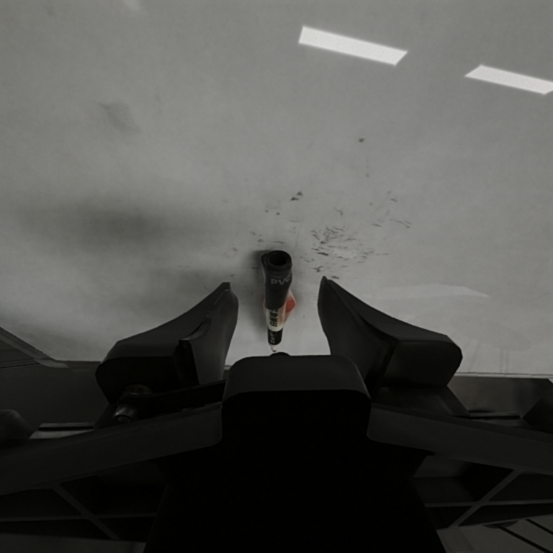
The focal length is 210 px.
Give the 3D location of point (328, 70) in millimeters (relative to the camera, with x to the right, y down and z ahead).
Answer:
(21, -83, 84)

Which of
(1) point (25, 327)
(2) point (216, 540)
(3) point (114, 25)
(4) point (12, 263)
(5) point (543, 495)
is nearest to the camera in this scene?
(2) point (216, 540)

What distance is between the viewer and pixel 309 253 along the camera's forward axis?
0.155 metres

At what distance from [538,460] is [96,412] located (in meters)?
1.229

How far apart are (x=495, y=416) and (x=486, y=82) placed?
0.422ft

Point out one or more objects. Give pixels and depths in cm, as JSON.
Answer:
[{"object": "whiteboard marker", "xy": [279, 277], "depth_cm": 13.0}]

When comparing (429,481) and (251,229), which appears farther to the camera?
(251,229)

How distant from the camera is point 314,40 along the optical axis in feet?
0.255

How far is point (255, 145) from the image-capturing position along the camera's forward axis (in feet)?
0.336

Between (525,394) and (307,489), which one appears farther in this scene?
(525,394)

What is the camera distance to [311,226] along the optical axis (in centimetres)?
13.8

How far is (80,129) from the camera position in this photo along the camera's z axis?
0.317 feet

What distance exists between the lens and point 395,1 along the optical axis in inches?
2.82

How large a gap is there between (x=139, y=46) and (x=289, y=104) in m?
0.060

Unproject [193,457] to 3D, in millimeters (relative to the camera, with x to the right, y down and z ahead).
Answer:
(-16, 34, 39)

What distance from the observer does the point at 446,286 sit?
18.7cm

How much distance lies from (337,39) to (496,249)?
0.579 ft

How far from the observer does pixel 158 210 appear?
0.127 meters
